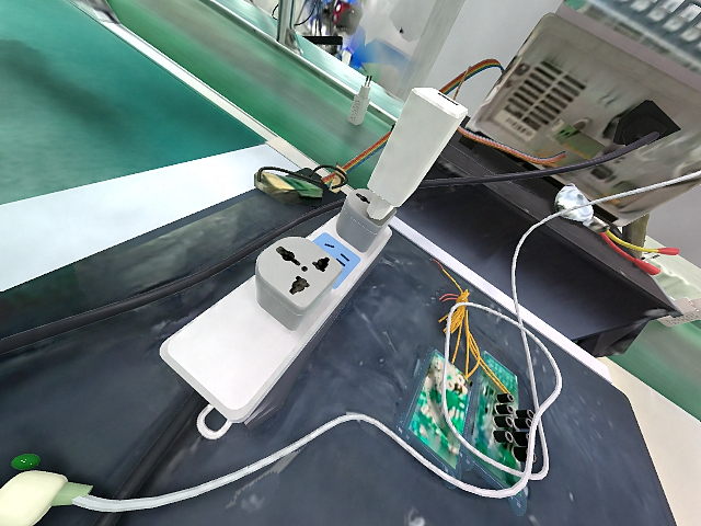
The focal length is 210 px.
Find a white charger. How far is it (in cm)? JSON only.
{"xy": [413, 132], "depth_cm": 10.2}
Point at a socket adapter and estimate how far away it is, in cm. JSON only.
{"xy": [298, 284], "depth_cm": 9.8}
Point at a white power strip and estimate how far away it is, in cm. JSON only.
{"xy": [222, 364], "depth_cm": 9.5}
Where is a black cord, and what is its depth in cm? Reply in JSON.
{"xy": [88, 317], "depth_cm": 9.8}
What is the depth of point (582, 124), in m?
0.22
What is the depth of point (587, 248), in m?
0.20
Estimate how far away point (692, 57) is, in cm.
15.1
